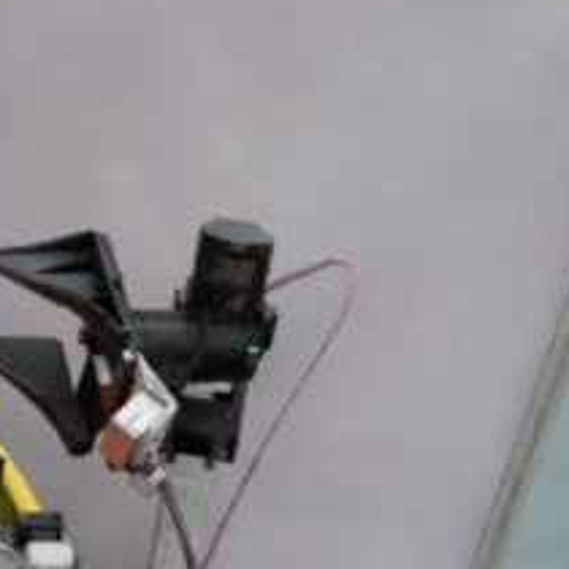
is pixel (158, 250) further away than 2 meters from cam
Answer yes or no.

No.

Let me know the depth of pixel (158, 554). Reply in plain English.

Depth: 1.14 meters.

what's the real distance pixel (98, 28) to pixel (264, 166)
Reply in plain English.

Roughly 0.23 meters in a straight line.

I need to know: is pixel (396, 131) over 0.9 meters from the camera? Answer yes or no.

Yes.

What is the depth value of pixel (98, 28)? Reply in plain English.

Somewhere near 1.28 meters.

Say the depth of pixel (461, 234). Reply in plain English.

It's roughly 1.24 meters from the lens.

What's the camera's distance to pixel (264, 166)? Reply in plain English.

Maybe 1.28 meters.

